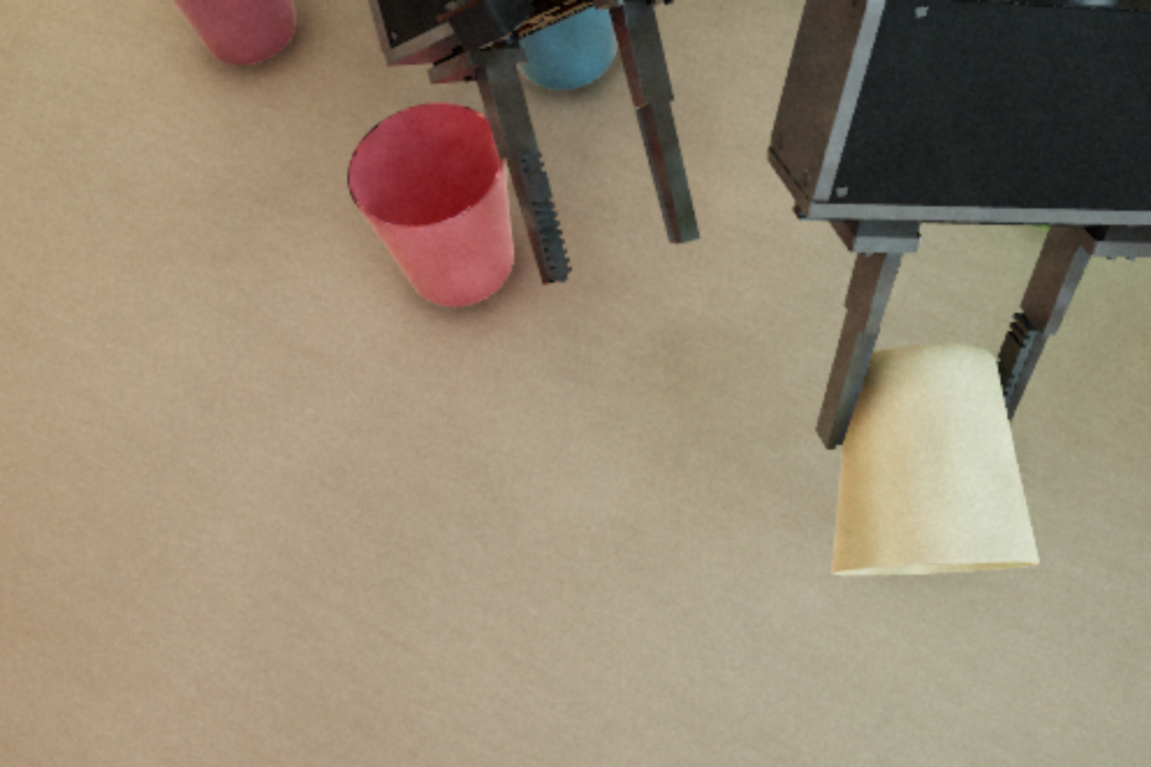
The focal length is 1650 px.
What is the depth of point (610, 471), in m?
0.782
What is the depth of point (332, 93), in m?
0.937
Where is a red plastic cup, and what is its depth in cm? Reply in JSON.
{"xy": [450, 202], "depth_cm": 85.6}
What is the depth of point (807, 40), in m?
0.544
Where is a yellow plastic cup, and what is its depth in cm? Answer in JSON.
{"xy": [936, 415], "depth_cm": 60.5}
